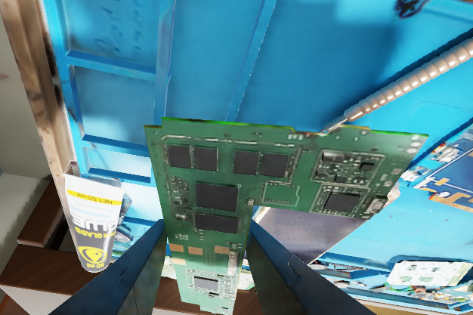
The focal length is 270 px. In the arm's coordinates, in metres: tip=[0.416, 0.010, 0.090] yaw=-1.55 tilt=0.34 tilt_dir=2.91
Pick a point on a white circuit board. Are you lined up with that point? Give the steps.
White circuit board: at (431, 271)
Spot straight below the gripper: (212, 150)
Offset right in the picture: about 0.215 m
Offset up in the picture: about -0.142 m
Picture right, in the arm's axes = (cos(yaw), sin(yaw)) = (cos(-1.55), sin(-1.55)) = (0.021, -1.000)
Picture up, in the arm's axes = (-sin(yaw), cos(yaw)) = (1.000, 0.021)
Move = offset right * picture right + offset up * picture up = 0.215 * (0.021, -1.000) + (-0.142) * (1.000, 0.021) = (-0.137, -0.218) m
Goal = tip + move = (0.416, 0.010) + (-0.137, -0.218) = (0.279, -0.208) m
Distance to move = sqrt((-0.137)^2 + (-0.218)^2) = 0.257 m
Lined up (within 0.02 m)? 0.257 >= 0.02, so no
